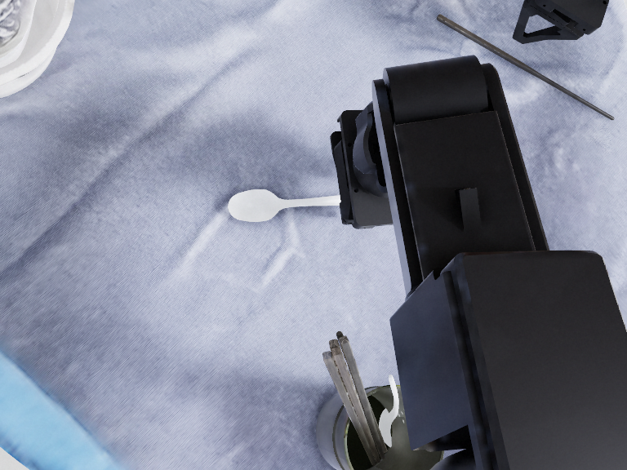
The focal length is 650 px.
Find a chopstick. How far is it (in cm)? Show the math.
Location: (456, 26)
Edge pixels: (437, 16), (613, 119)
Size in the image = √((613 - 437)² + (119 - 16)²) = 204 px
Actual size ≈ 24.9 cm
Depth = focal length · actual size / size in the image = 650 · 24.9 / 204 = 79.3 cm
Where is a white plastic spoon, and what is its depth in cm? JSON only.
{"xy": [242, 203], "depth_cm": 63.0}
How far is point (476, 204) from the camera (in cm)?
34.9
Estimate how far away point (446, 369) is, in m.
0.302
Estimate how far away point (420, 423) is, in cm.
33.4
